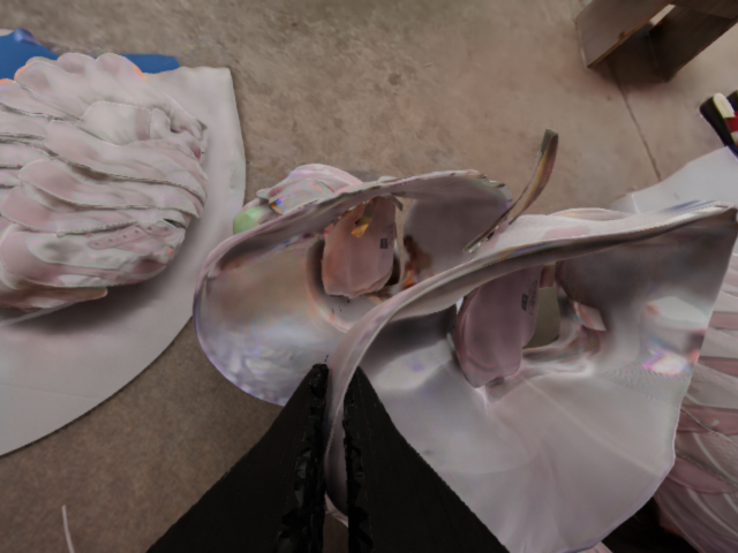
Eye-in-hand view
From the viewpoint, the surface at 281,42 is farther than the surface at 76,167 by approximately 32.0 cm.
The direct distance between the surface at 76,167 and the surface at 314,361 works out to 45.7 cm.
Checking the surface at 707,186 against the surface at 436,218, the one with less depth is the surface at 436,218.
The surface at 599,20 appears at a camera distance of 93.1 cm.
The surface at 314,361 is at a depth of 18.3 cm.
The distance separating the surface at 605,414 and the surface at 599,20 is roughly 118.0 cm.
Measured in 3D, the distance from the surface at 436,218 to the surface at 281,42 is 67.6 cm.
